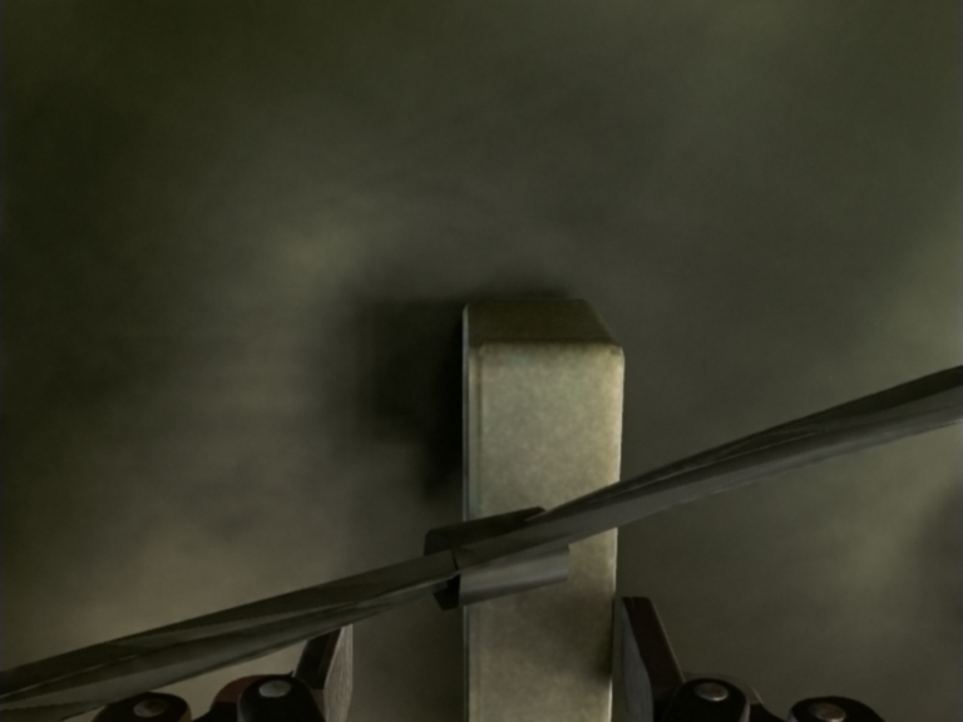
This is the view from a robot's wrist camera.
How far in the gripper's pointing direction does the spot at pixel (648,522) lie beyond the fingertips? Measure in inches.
Roughly 1.8 in
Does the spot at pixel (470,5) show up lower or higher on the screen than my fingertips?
Higher
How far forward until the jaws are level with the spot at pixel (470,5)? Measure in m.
Roughly 0.047 m
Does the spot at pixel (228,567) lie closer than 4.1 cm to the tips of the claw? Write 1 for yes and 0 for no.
0
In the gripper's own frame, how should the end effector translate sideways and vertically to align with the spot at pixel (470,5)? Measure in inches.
Left by 0.1 in; up by 5.2 in
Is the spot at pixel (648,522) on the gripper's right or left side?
Right
